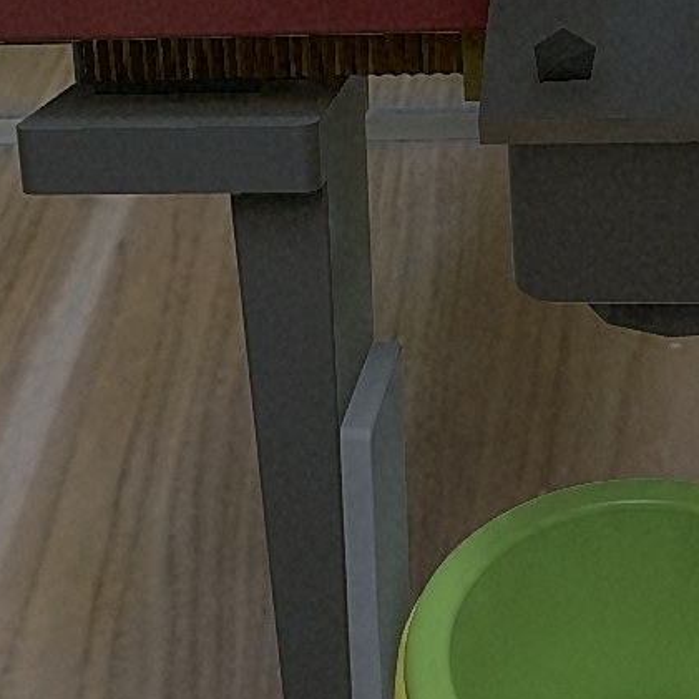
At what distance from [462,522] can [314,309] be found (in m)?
0.276

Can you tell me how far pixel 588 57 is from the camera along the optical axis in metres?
0.124

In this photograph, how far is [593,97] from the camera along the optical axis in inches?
4.84

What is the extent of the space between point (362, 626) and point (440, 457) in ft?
0.914

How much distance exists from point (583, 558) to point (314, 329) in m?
0.056

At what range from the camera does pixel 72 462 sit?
471 mm

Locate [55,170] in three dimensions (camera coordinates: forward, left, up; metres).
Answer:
(0.166, 0.026, 0.016)

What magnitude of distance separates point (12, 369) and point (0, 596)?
86 millimetres

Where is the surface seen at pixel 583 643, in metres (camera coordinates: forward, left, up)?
(0.220, -0.028, -0.035)

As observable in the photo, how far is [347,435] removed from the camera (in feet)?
0.579

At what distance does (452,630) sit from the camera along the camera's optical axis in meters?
0.197

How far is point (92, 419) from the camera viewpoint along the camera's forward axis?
1.587 ft

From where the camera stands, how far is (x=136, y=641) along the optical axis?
0.421 metres

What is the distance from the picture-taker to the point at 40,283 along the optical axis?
1.748 ft

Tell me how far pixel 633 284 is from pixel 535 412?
1.115 ft

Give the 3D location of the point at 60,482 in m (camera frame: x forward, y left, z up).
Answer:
(0.466, 0.073, -0.033)

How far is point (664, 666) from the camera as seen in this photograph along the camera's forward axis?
8.75 inches
